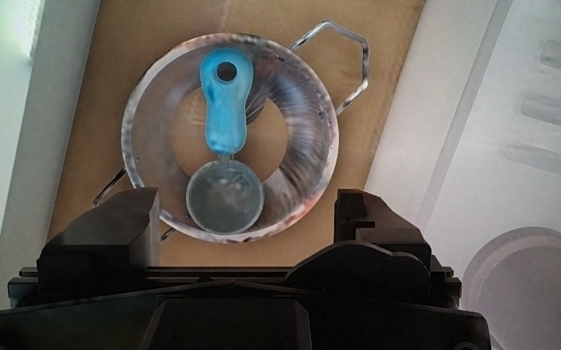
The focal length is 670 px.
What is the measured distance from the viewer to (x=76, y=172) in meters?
0.33

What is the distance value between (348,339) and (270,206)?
0.20m

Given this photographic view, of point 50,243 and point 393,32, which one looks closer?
point 50,243

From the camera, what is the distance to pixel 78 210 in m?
0.33

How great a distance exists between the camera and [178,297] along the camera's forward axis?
12.5 centimetres

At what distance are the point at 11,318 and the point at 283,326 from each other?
0.05 meters

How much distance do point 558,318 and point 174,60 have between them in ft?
0.62

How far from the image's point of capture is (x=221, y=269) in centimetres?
15.2

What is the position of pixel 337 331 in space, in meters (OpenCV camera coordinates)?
(0.011, 0.030, 0.129)

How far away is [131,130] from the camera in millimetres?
301

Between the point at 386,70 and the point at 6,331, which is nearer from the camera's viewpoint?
the point at 6,331

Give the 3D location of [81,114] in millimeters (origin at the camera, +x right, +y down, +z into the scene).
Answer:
(-96, -29, 323)

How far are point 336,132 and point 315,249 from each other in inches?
2.85

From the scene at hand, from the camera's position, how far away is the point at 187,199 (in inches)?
12.17

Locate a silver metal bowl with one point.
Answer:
(299,184)

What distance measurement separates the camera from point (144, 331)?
0.13m

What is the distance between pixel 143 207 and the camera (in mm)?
167

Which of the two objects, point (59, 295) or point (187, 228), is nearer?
point (59, 295)
